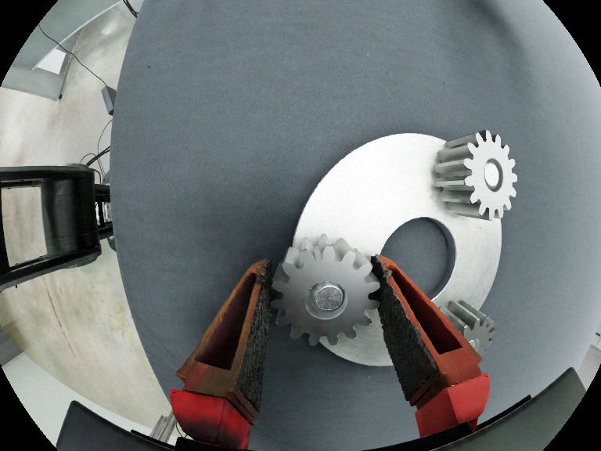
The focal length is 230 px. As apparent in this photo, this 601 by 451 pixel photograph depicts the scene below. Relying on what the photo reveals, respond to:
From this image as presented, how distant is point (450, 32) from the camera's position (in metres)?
0.096

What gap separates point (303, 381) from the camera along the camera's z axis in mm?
127

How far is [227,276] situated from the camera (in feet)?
0.380

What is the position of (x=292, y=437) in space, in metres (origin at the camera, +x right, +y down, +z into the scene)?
(-0.007, 0.184, 0.138)

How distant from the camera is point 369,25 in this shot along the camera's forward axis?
0.097m

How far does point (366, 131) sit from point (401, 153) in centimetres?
2.1

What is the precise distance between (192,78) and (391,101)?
0.368 feet

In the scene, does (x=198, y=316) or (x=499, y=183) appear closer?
(x=499, y=183)

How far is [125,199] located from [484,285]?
0.765 feet

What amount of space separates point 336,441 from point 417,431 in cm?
8.8

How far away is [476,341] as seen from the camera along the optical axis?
9.1cm

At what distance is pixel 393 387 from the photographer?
0.130 metres

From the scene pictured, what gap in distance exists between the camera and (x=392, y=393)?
5.16 inches

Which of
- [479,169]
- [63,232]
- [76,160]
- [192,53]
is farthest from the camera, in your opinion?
[76,160]

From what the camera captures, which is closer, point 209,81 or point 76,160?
point 209,81

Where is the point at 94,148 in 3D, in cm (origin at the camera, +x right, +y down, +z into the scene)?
(-126.5, -47.3, 93.5)

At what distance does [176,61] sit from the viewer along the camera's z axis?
0.322 feet
